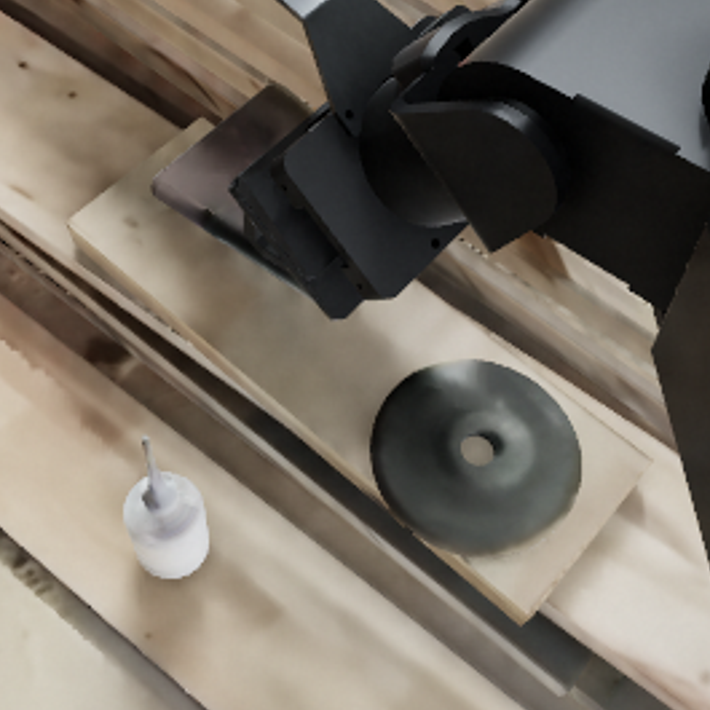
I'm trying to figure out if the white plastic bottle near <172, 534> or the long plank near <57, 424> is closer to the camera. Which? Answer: The white plastic bottle
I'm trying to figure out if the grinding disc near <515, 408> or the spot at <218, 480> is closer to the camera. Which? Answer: The grinding disc near <515, 408>
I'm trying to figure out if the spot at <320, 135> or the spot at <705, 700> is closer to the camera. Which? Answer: The spot at <320, 135>
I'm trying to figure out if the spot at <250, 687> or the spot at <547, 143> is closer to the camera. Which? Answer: The spot at <547, 143>
